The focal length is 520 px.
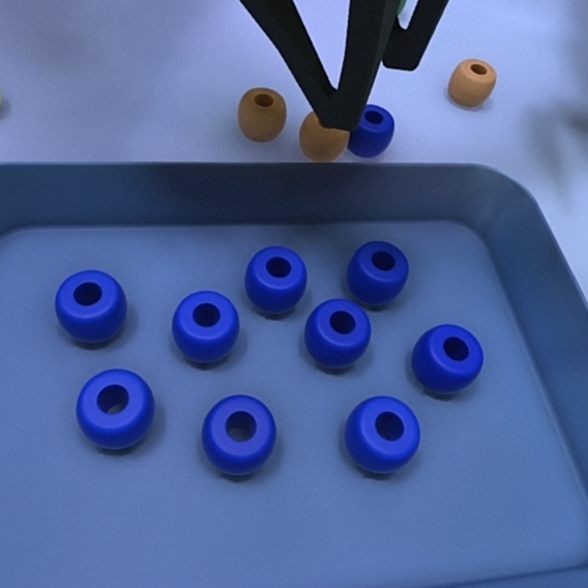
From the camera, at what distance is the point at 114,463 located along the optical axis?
7.67 inches

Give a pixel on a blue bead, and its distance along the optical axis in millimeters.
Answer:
(201,319), 223 millimeters

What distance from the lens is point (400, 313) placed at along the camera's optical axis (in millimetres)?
251

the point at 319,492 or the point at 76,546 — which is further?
the point at 319,492

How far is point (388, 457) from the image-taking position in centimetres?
19.2

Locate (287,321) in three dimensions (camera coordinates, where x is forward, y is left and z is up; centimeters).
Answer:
(23.9, 0.3, -1.2)

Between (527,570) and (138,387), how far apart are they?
16.0 cm

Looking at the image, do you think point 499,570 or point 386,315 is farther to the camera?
point 386,315

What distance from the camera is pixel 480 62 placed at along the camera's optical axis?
0.341 meters

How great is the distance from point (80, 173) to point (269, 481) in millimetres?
152

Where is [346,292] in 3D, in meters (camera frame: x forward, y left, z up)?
(0.252, -0.025, 0.001)

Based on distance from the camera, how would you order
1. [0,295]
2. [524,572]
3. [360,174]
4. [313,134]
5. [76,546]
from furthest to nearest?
[313,134] → [360,174] → [0,295] → [524,572] → [76,546]

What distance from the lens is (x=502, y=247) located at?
270 millimetres

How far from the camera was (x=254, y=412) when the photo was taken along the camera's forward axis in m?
0.192

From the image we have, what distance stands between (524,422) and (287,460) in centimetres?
10.6

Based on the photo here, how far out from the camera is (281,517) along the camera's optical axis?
0.195 metres

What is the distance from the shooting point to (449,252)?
0.276 meters

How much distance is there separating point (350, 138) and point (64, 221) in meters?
0.161

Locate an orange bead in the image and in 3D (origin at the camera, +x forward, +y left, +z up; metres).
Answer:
(266, 116), at (0.283, 0.015, 0.097)
